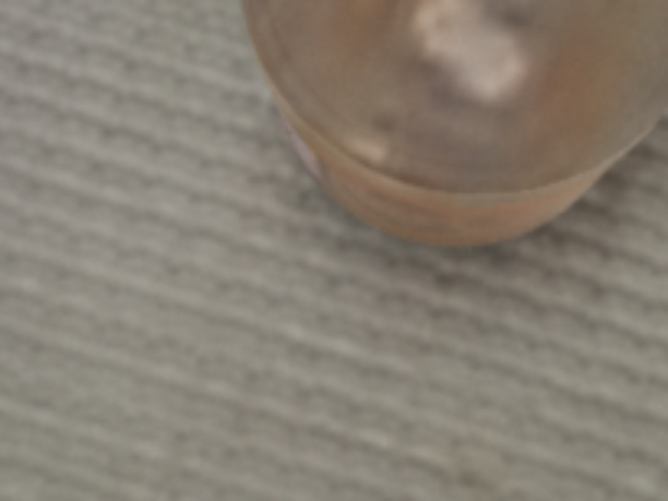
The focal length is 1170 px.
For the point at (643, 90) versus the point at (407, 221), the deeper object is the point at (407, 221).
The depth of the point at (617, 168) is 26.1 cm.
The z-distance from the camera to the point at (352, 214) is 26.2 cm.
